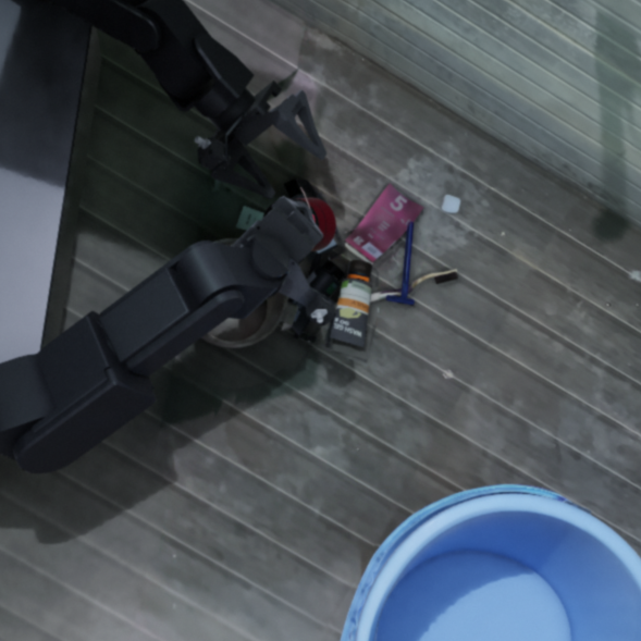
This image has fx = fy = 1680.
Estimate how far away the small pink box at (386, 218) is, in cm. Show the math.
Physical span ~ 10.6 cm
Edges: (353, 253), (406, 198)
Span in pixels = sqrt((406 - 353)**2 + (253 - 198)**2) = 76 px
Distance from the camera = focal length * physical span / span in pixels = 1680 * 10.6 / 76 = 234.3 cm
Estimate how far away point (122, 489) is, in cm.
227.6
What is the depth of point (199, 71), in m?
1.913
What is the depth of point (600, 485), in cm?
236.9
